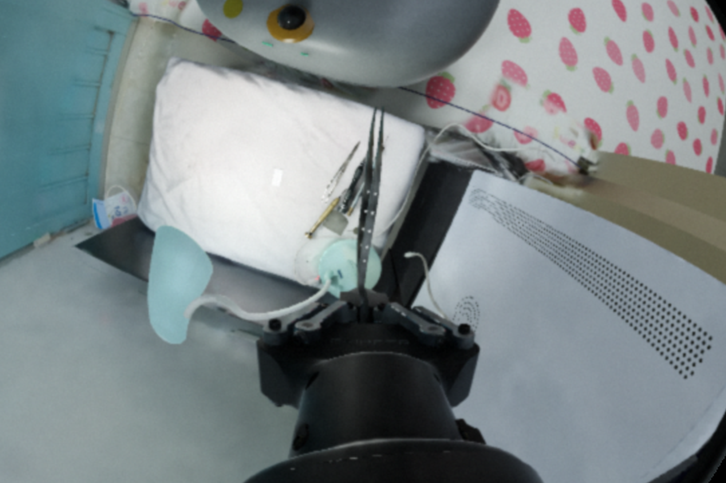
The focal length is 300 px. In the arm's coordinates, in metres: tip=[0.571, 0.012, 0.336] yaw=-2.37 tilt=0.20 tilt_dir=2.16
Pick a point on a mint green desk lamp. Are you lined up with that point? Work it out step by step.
Mint green desk lamp: pixel (166, 281)
Going straight down, the gripper lands at: (362, 200)
Gap right in the image ≈ -0.208 m
Gap up in the image ≈ -0.033 m
Image right, in the arm's axes = (cos(yaw), sin(yaw)) = (cos(-2.37), sin(-2.37)) = (-0.717, -0.697)
Image up, in the arm's axes = (-sin(yaw), cos(yaw)) = (0.697, -0.717)
Move = gap right × image right + gap up × image up = -0.208 × (-0.717, -0.697) + (-0.033) × (0.697, -0.717) = (0.126, 0.169) m
Goal = tip + move = (0.571, 0.012) + (0.126, 0.169) = (0.697, 0.181) m
Length of the move = √(0.126² + 0.169²) = 0.211 m
Lined up (within 0.02 m)? 0.211 ≥ 0.02, so no
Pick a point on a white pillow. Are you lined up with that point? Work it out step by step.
White pillow: pixel (245, 216)
Going straight down, the gripper lands at: (362, 200)
Gap right in the image ≈ -0.224 m
Gap up in the image ≈ -0.038 m
Image right, in the arm's axes = (cos(yaw), sin(yaw)) = (cos(-2.37), sin(-2.37)) = (-0.717, -0.697)
Image up, in the arm's axes = (-sin(yaw), cos(yaw)) = (0.697, -0.717)
Move = gap right × image right + gap up × image up = -0.224 × (-0.717, -0.697) + (-0.038) × (0.697, -0.717) = (0.134, 0.183) m
Goal = tip + move = (0.571, 0.012) + (0.134, 0.183) = (0.705, 0.195) m
Length of the move = √(0.134² + 0.183²) = 0.227 m
Lined up (within 0.02 m)? 0.227 ≥ 0.02, so no
